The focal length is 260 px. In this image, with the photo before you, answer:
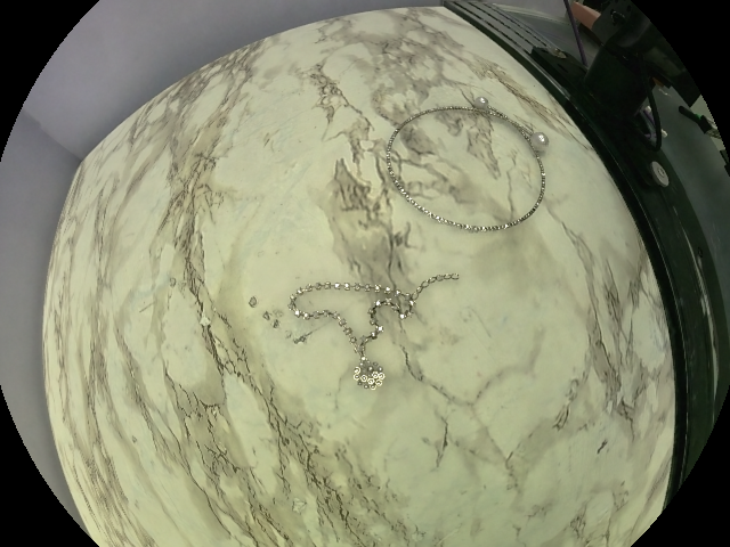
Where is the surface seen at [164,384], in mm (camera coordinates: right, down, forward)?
(-135, 75, 130)

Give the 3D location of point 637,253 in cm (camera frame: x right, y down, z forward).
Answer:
(19.5, -1.4, 11.6)

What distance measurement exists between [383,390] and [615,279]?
16.1cm

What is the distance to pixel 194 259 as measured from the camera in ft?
0.496

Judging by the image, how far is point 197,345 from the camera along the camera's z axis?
13.5 cm

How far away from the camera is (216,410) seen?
0.123 m

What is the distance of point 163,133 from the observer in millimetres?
207

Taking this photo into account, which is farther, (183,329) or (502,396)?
(183,329)

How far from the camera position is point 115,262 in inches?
6.50

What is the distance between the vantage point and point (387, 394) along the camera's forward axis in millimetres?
117

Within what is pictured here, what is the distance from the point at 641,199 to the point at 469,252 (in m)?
0.179

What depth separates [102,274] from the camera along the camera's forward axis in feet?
0.543

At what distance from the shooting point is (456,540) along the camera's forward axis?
8.6 centimetres

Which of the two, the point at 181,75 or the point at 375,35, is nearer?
the point at 375,35

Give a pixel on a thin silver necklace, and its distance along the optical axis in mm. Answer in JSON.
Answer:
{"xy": [542, 140], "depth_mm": 133}

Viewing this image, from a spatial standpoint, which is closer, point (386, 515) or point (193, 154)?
point (386, 515)

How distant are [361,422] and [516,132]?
0.694 feet

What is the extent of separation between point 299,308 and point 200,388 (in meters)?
0.084
